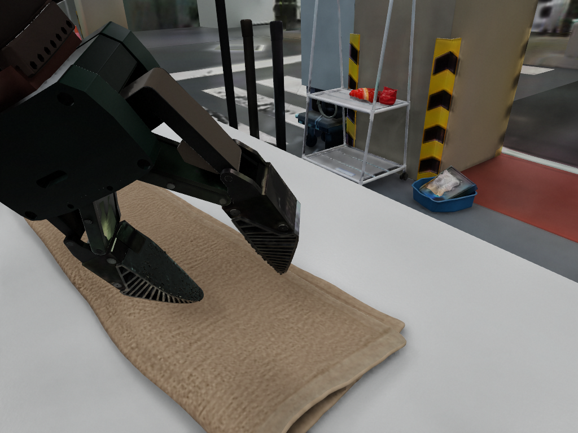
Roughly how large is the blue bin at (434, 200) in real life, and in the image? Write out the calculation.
Real size ≈ 28.8 cm
Edges: (420, 204), (472, 181)
Size in pixels = √((472 - 420)² + (204 - 181)²) = 57 px
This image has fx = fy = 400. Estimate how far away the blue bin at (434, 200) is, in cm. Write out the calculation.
Depth = focal length · real size / size in pixels = 400 · 28.8 / 57 = 202.1 cm
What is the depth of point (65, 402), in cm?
28.0
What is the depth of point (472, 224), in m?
1.968
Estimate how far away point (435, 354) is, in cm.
30.4
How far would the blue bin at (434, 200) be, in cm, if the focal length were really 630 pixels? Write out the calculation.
Depth = focal length · real size / size in pixels = 630 · 28.8 / 57 = 318.3 cm
